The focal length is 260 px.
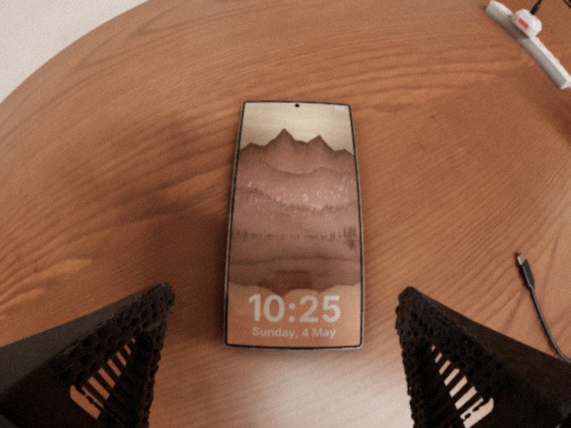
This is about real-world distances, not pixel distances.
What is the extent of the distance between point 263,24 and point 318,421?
34.0 centimetres

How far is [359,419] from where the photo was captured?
123mm

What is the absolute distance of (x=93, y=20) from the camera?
234mm

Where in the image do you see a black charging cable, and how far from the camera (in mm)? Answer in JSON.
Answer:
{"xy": [538, 307], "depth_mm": 135}

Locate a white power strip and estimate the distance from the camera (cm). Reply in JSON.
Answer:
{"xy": [493, 12], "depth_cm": 26.4}

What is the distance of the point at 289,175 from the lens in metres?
0.159

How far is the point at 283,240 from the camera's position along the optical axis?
0.484 feet

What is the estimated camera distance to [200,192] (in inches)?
6.56

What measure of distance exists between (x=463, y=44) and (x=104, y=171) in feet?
1.364

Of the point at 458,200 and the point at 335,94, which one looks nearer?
the point at 458,200

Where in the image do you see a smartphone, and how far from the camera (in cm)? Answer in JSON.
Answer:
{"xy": [284, 289], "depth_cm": 14.0}

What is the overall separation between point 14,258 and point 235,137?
0.238m

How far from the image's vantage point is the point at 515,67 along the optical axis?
9.00 inches

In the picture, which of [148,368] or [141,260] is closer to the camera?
[148,368]

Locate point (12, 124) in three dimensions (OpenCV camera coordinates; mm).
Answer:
(-363, -119, 197)

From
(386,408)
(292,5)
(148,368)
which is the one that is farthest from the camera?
(292,5)

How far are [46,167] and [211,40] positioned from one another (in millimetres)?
204

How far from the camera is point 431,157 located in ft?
0.579

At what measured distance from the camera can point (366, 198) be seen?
0.544 feet

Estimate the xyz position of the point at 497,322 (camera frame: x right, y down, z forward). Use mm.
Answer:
(157, 80, 138)
